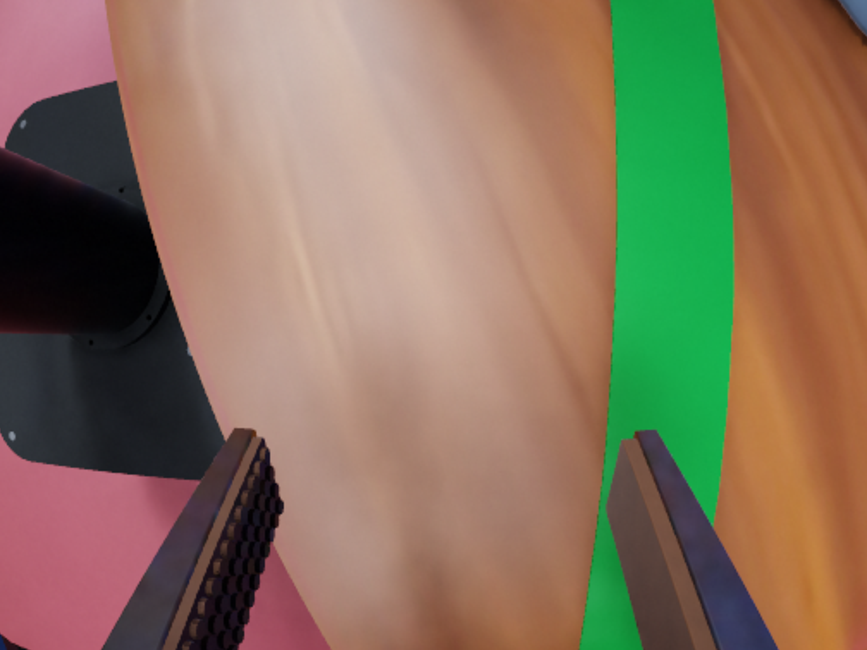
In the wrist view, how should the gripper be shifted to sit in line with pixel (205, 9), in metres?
left 0.113 and up 0.106

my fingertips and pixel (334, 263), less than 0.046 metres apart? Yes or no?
No.

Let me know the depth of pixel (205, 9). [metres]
0.211

